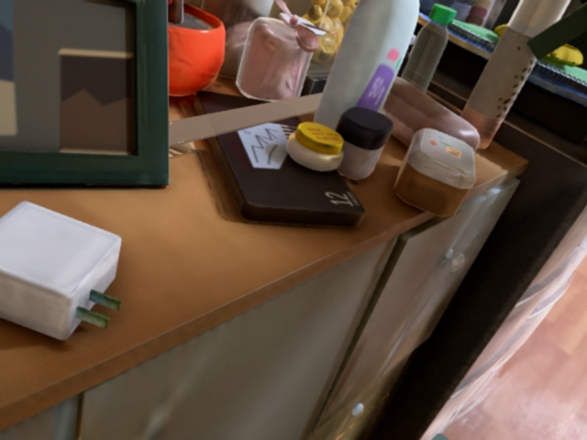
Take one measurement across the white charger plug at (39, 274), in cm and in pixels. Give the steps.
Physical span ≈ 5.8 cm
Endpoints: (21, 324), (62, 214)
Apparent span = √((62 - 21)² + (324 - 214)²) = 117 px
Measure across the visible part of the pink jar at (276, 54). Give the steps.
Physical span ≈ 7.1 cm
Endpoints: (246, 36), (306, 73)
Apparent span = √((306 - 246)² + (73 - 36)²) = 70 px
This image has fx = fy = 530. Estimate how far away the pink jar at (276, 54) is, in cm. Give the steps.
Distance from the camera = focal length · physical span / apparent span = 530 · 7.1 / 70 = 53.8 cm
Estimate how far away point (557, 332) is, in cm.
186.7
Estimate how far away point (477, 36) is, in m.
0.696
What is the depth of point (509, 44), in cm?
58.7
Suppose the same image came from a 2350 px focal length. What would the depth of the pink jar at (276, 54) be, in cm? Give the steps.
Distance from the camera = focal length · physical span / apparent span = 2350 · 7.1 / 70 = 238.4 cm
